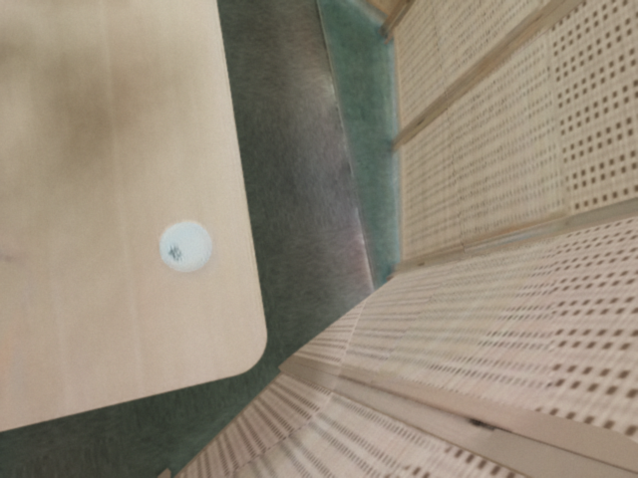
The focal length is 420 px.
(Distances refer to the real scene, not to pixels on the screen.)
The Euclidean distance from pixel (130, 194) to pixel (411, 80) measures 47.0 inches.
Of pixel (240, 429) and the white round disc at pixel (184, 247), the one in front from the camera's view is the white round disc at pixel (184, 247).
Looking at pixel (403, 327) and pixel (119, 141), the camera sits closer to pixel (119, 141).
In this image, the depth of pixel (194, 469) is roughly 40.4 inches.
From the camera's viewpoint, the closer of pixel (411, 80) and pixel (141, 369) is pixel (141, 369).
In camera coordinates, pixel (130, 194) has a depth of 23.7 inches.
